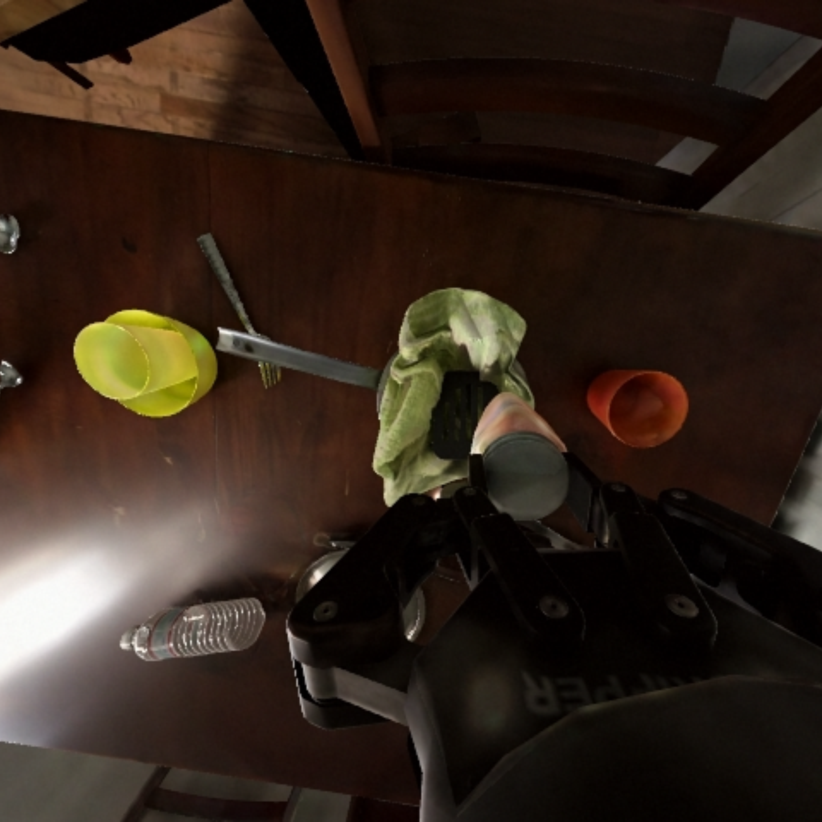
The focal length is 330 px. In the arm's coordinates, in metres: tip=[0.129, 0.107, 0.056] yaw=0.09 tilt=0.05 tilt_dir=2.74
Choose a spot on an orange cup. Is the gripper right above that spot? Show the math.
Orange cup: at (651, 420)
Spot straight below the gripper: (501, 422)
Offset right in the image ≈ 0.175 m
Offset up in the image ≈ -0.031 m
Image right, in the arm's axes = (cos(yaw), sin(yaw)) = (cos(0.09), sin(0.09)) = (0.996, 0.090)
Image up, in the arm's axes = (-sin(yaw), cos(yaw)) = (-0.090, 0.996)
Move = offset right × image right + offset up × image up = 0.175 × (0.996, 0.090) + (-0.031) × (-0.090, 0.996) = (0.177, -0.015) m
Goal = tip + move = (0.129, 0.107) + (0.177, -0.015) = (0.306, 0.092) m
Distance to move = √(0.177² + (-0.015)²) = 0.178 m
Lined up (within 0.02 m)? 0.178 ≥ 0.02, so no
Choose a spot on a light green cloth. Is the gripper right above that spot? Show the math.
Light green cloth: at (432, 348)
Spot straight below the gripper: (501, 422)
Offset right in the image ≈ -0.059 m
Offset up in the image ≈ 0.054 m
Image right, in the arm's axes = (cos(yaw), sin(yaw)) = (cos(0.09), sin(0.09)) = (0.996, 0.090)
Image up, in the arm's axes = (-sin(yaw), cos(yaw)) = (-0.090, 0.996)
Move = offset right × image right + offset up × image up = -0.059 × (0.996, 0.090) + 0.054 × (-0.090, 0.996) = (-0.064, 0.048) m
Goal = tip + move = (0.129, 0.107) + (-0.064, 0.048) = (0.065, 0.155) m
Distance to move = √((-0.064)² + 0.048²) = 0.080 m
Lined up (within 0.02 m)? 0.080 ≥ 0.02, so no
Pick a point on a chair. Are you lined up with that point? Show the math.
Chair: at (418, 84)
Spot straight below the gripper: (501, 422)
Offset right in the image ≈ -0.070 m
Offset up in the image ≈ 0.293 m
Image right, in the arm's axes = (cos(yaw), sin(yaw)) = (cos(0.09), sin(0.09)) = (0.996, 0.090)
Image up, in the arm's axes = (-sin(yaw), cos(yaw)) = (-0.090, 0.996)
Move = offset right × image right + offset up × image up = -0.070 × (0.996, 0.090) + 0.293 × (-0.090, 0.996) = (-0.096, 0.286) m
Goal = tip + move = (0.129, 0.107) + (-0.096, 0.286) = (0.033, 0.393) m
Distance to move = √((-0.096)² + 0.286²) = 0.302 m
Lined up (within 0.02 m)? 0.302 ≥ 0.02, so no
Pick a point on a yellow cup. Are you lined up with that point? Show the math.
Yellow cup: at (151, 351)
Spot straight below the gripper: (501, 422)
Offset right in the image ≈ -0.343 m
Offset up in the image ≈ 0.055 m
Image right, in the arm's axes = (cos(yaw), sin(yaw)) = (cos(0.09), sin(0.09)) = (0.996, 0.090)
Image up, in the arm's axes = (-sin(yaw), cos(yaw)) = (-0.090, 0.996)
Move = offset right × image right + offset up × image up = -0.343 × (0.996, 0.090) + 0.055 × (-0.090, 0.996) = (-0.347, 0.024) m
Goal = tip + move = (0.129, 0.107) + (-0.347, 0.024) = (-0.218, 0.131) m
Distance to move = √((-0.347)² + 0.024²) = 0.348 m
Lined up (within 0.02 m)? 0.348 ≥ 0.02, so no
